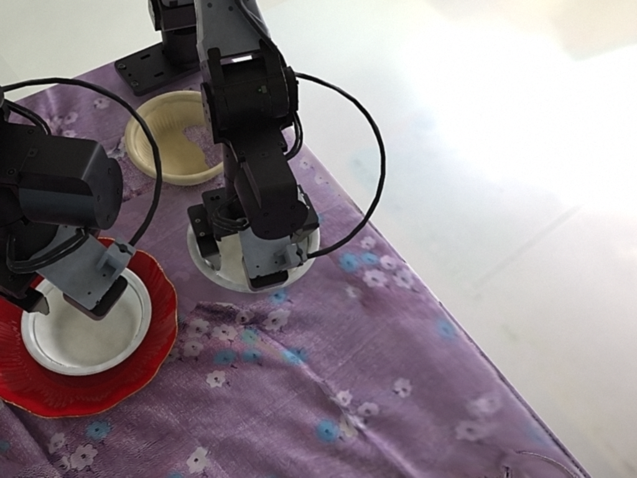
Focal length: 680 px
- Camera-to-point (15, 104) range (centimeters)? Roughly is fine.
- 52 cm
- For my depth test, please say which of point (183, 172) and point (164, 345) is the farther object.
- point (183, 172)
- Depth comparison between point (7, 244) and point (29, 323): which is farther?
- point (29, 323)
- Kindly provide the distance between point (15, 104) and point (183, 172). (in centimeters) Roughly is fine.
- 38 cm
- How far away does point (18, 126) sit from the point where this was shot (centimeters)? Roughly is fine.
- 50 cm
- Estimate depth: point (201, 267). (in centimeters) Roughly is fine.
- 77 cm
